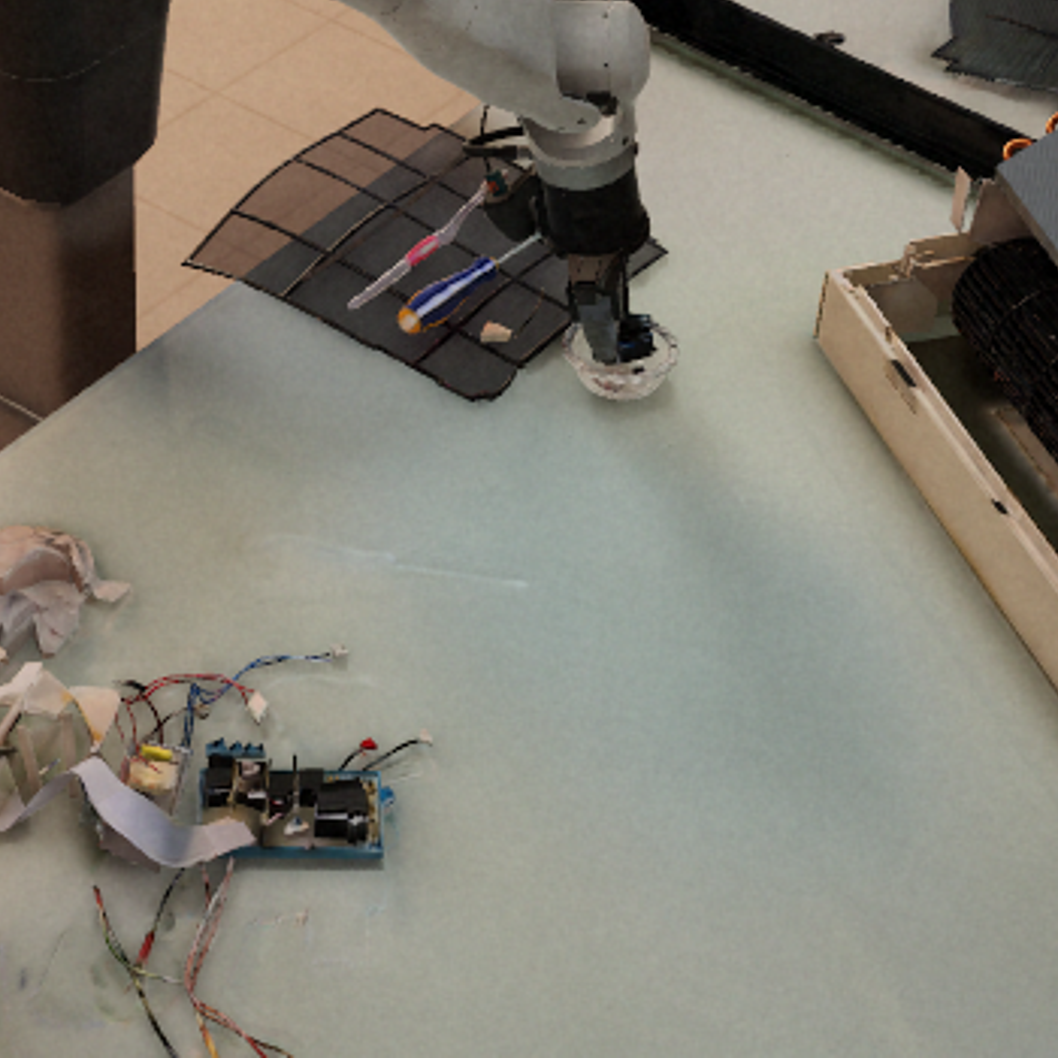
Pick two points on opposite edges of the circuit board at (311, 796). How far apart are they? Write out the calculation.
Actual span ≈ 12.5 cm
Opposite edges: (200, 802), (392, 793)
Span in the image = √((392 - 200)² + (802 - 793)²) = 192 px
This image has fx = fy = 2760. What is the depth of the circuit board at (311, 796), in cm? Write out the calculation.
Depth = focal length · actual span / span in the image = 2760 · 12.5 / 192 = 179.7 cm
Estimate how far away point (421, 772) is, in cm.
182.9
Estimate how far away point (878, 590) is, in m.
2.00
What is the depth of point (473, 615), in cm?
195.0
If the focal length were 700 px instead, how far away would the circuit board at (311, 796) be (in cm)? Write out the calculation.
Depth = focal length · actual span / span in the image = 700 · 12.5 / 192 = 45.6 cm
